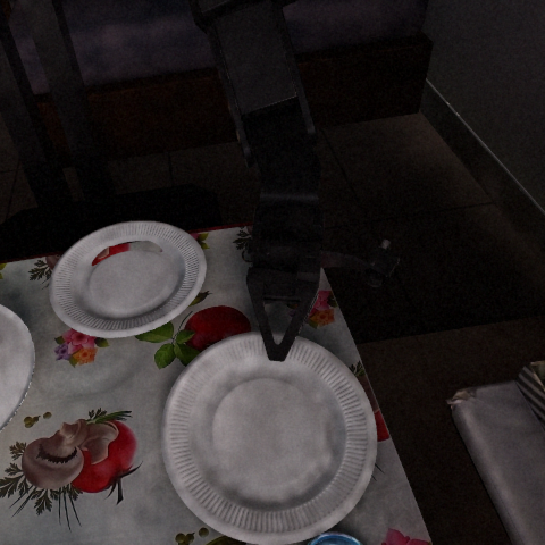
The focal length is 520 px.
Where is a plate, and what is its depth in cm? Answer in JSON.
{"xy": [302, 458], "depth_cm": 44.2}
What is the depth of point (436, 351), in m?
1.303
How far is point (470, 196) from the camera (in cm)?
168.4
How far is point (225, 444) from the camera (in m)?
0.456
